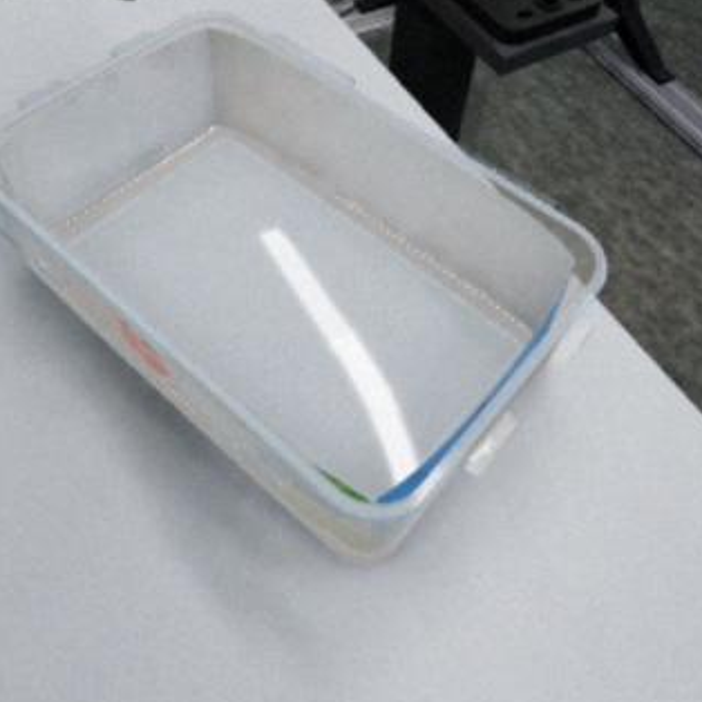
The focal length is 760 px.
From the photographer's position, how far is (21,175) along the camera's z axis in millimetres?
270

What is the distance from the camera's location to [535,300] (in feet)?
0.898

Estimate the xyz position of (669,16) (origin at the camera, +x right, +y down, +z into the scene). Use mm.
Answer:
(612, -644, 1381)

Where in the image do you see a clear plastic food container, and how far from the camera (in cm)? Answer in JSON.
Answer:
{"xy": [231, 285], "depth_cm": 29.4}

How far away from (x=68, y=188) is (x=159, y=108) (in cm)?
5.0

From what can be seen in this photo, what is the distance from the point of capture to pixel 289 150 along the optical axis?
32.2 cm

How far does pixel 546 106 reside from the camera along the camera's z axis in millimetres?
1238

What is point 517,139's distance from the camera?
1195mm

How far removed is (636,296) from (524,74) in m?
0.471

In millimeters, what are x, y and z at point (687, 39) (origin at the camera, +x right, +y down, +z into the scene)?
(629, -585, 1349)

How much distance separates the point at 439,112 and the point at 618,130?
2.666 feet

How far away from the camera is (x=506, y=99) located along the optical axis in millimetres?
1242

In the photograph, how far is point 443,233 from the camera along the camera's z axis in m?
0.289

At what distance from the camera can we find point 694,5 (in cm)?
140.3

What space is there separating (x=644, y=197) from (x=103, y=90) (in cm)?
103.4
